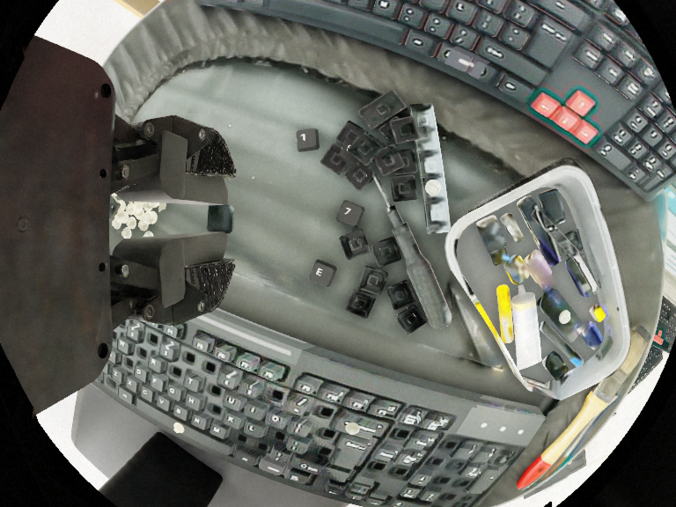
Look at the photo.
Looking at this photo, what's the depth of the paint brush seen at 589,412?
Approximately 0.216 m.

From the paint brush seen at 589,412, how far is the surface at 246,454?
Approximately 0.313 m.

Could you figure out which of the loose keycap seen at 218,215 and the black keycap seen at 354,217 is farther away?
The black keycap.

Camera-wise, the surface at 595,290 or the surface at 163,323, which is closer?
The surface at 163,323.

